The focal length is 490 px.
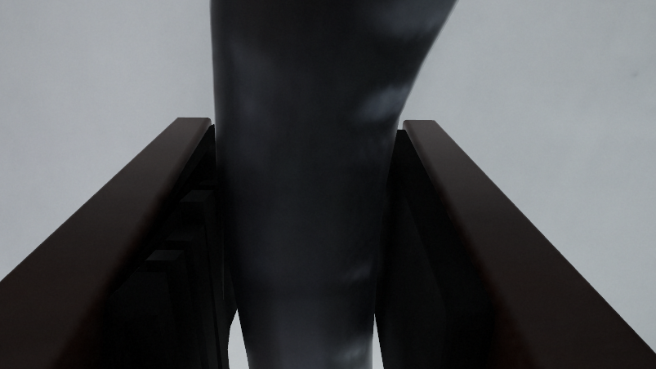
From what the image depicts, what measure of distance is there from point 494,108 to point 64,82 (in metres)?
0.140

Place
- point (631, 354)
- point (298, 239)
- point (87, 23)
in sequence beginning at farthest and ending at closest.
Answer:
point (87, 23) → point (298, 239) → point (631, 354)

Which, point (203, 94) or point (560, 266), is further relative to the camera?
point (203, 94)

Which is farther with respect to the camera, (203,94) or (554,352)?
(203,94)

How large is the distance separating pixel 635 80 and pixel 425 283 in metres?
0.149

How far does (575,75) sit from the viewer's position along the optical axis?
150mm

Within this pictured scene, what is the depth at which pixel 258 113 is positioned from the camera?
0.040 m

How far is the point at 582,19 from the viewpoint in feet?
0.459

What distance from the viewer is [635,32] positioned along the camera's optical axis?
14.1 cm

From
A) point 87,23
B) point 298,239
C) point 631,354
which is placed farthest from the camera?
point 87,23

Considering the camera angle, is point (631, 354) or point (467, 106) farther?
point (467, 106)

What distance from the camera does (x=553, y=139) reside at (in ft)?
0.538

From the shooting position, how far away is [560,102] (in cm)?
15.6

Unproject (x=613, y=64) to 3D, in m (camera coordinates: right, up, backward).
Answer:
(0.087, 0.037, -0.148)

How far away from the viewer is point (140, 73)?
6.20 inches

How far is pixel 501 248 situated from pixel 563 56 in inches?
5.24

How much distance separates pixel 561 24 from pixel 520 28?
12 millimetres

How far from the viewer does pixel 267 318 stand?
0.175ft

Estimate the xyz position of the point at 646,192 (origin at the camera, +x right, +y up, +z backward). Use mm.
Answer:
(116, -3, -175)

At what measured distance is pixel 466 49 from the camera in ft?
0.482

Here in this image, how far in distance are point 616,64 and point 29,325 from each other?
165 mm

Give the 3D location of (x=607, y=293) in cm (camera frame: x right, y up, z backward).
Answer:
(12.1, -4.7, -20.8)
